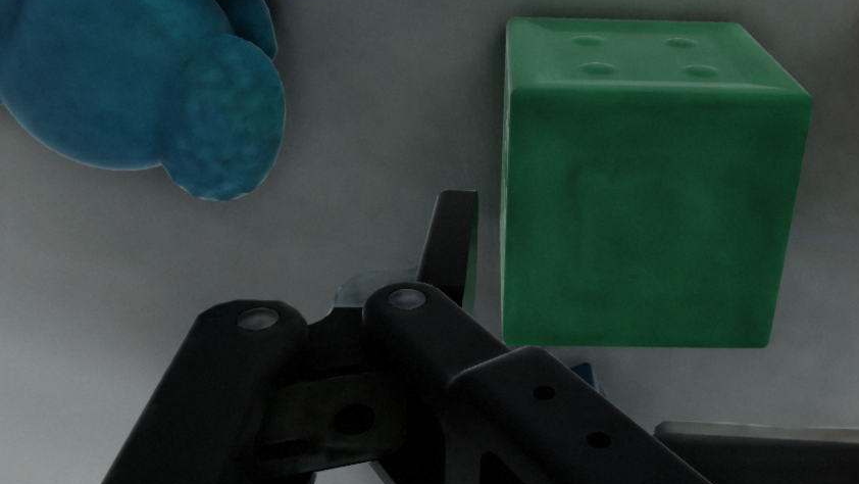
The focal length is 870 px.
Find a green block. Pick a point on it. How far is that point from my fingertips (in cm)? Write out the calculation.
Where the fingertips would meet: pixel (677, 220), depth ≈ 17.1 cm
Green block: pixel (648, 175), depth ≈ 16.1 cm
Forward = object depth - fingertip depth = 16.1 - 17.1 = -1.0 cm
Right of the fingertips ≈ -0.7 cm
Down from the fingertips ≈ -0.9 cm
Straight-line distance = sqrt(forward^2 + right^2 + down^2) = sqrt((-1.0)^2 + (-0.7)^2 + (-0.9)^2) = 1.5 cm
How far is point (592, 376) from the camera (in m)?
0.236
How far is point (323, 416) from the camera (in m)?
0.111
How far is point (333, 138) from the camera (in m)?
0.213
